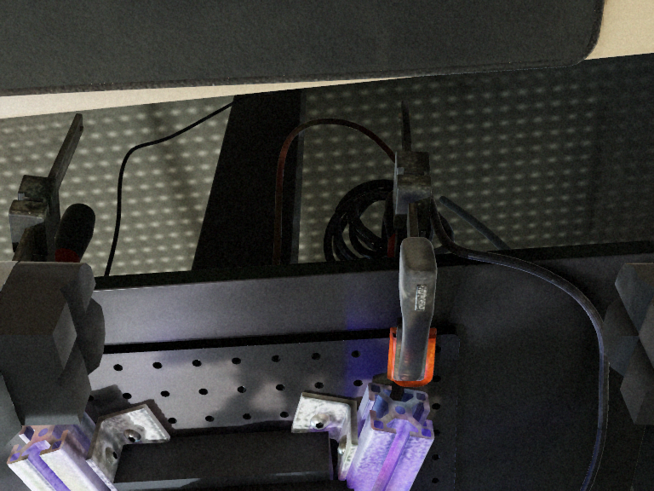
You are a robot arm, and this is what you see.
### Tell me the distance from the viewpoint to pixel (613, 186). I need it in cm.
about 128.2 cm

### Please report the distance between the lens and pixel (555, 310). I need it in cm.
about 46.8 cm

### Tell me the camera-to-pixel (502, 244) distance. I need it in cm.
about 108.1 cm

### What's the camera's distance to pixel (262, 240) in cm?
about 62.8 cm

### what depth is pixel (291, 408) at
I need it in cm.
about 50.4 cm

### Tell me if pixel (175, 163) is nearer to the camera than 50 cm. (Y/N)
N

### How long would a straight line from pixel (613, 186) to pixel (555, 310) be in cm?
about 89.6 cm

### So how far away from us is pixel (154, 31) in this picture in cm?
about 33.7 cm

